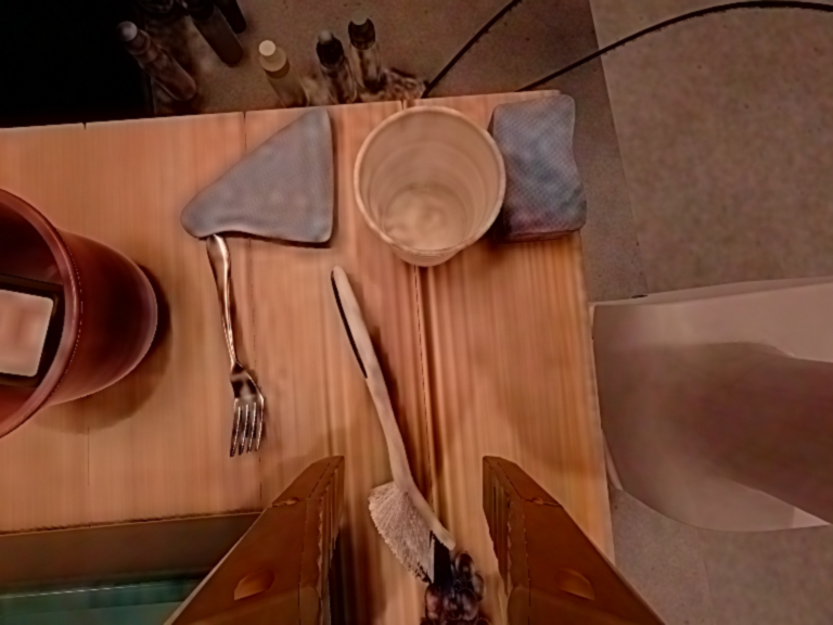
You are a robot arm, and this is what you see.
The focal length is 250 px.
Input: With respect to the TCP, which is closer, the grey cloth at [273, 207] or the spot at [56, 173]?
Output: The grey cloth.
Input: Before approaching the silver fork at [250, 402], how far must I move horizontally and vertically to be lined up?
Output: Left 14.5 cm, up 0.6 cm.
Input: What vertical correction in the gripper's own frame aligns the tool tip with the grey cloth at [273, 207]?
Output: Up 17.6 cm.
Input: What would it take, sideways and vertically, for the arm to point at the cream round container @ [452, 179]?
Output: Right 3.1 cm, up 19.5 cm.
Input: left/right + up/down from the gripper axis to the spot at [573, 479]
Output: Right 13.8 cm, down 6.1 cm.
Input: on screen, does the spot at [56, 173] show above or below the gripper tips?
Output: Above.
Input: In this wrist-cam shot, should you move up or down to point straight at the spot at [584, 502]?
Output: Down.
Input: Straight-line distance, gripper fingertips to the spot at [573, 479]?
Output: 18.2 cm.
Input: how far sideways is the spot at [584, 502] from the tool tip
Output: Right 14.7 cm.
